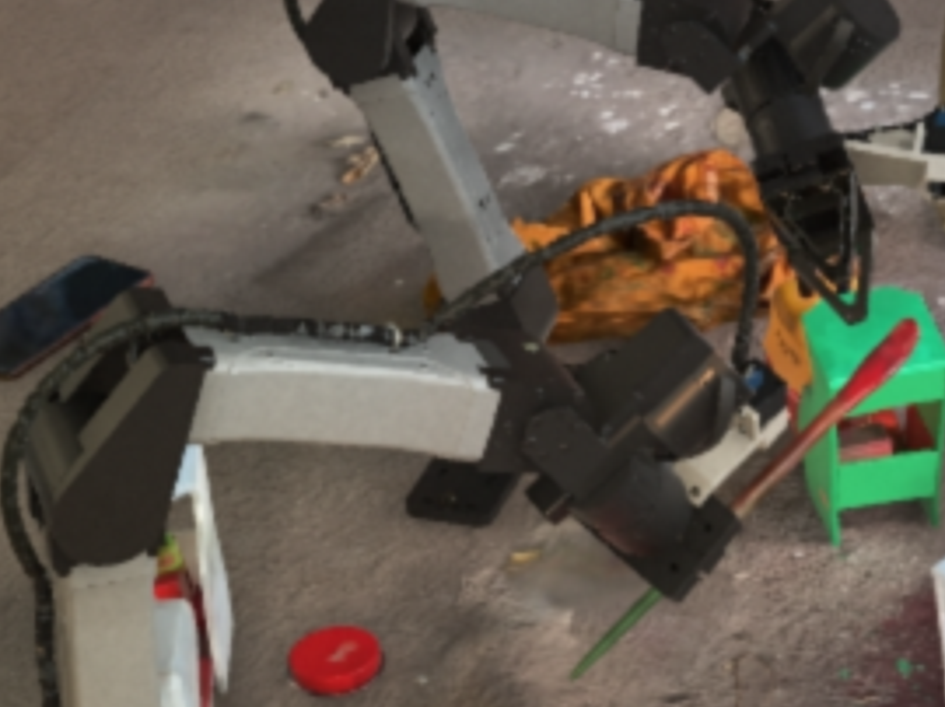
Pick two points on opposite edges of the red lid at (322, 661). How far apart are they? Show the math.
Real size ≈ 6.7 cm
Edge pixels: (287, 661), (385, 661)
Size in pixels = 385 - 287 = 98 px
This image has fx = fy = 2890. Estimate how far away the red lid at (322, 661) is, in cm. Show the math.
Depth = focal length * real size / size in pixels = 2890 * 6.7 / 98 = 197.6 cm
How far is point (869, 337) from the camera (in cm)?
204.8
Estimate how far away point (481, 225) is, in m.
2.128
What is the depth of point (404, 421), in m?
1.597
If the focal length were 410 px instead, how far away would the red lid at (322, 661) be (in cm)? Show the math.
Depth = focal length * real size / size in pixels = 410 * 6.7 / 98 = 28.0 cm
